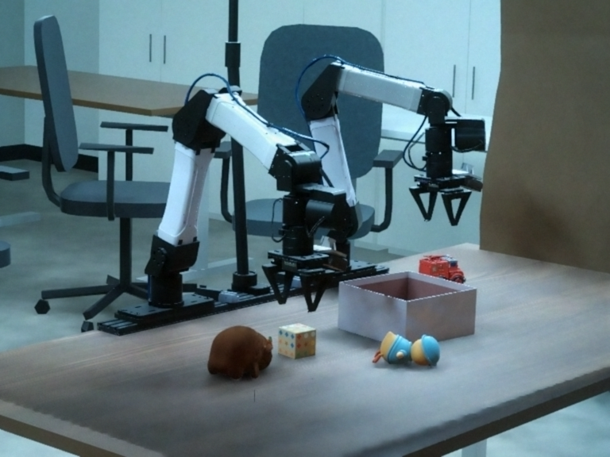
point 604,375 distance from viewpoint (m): 2.9
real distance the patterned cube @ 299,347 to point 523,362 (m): 0.4
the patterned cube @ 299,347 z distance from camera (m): 3.0
